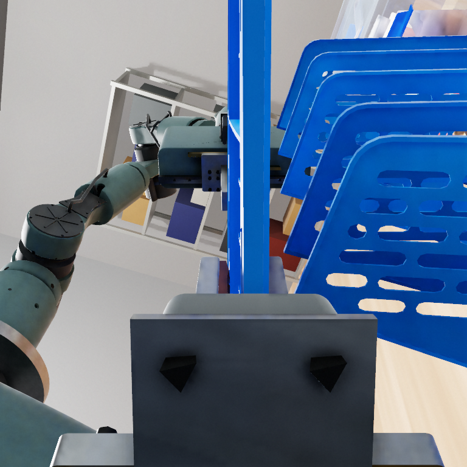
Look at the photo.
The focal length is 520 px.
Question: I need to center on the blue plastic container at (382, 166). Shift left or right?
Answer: right

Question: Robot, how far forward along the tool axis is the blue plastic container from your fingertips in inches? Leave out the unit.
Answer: 2.1

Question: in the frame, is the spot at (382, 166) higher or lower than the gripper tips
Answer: higher

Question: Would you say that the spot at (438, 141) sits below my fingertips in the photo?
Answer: no

